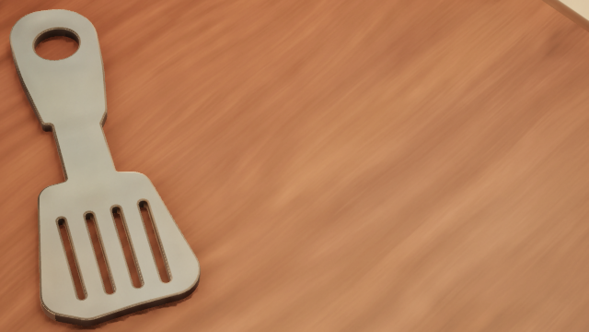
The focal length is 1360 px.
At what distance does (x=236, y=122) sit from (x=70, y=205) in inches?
2.06

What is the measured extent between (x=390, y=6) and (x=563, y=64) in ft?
0.172

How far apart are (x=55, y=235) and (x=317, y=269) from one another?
0.065 m

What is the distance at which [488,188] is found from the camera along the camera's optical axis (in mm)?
360

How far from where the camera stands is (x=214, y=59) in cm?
37.8

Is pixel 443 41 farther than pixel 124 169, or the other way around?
pixel 443 41

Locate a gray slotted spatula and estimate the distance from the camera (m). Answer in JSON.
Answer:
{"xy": [68, 95], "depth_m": 0.361}

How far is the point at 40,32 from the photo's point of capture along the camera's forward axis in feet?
1.225

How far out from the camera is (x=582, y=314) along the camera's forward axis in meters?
0.339

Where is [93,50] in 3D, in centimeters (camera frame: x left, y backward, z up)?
(5.5, -37.1, 3.2)

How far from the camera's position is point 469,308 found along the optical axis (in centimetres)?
33.7

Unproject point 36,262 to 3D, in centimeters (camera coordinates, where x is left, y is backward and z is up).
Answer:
(6.3, -33.4, -2.4)

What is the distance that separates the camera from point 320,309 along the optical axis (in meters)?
0.333

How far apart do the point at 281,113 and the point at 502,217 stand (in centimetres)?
6.6

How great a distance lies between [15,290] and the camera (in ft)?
1.078

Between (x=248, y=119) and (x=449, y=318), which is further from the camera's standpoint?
(x=248, y=119)

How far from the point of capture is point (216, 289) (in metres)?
0.334
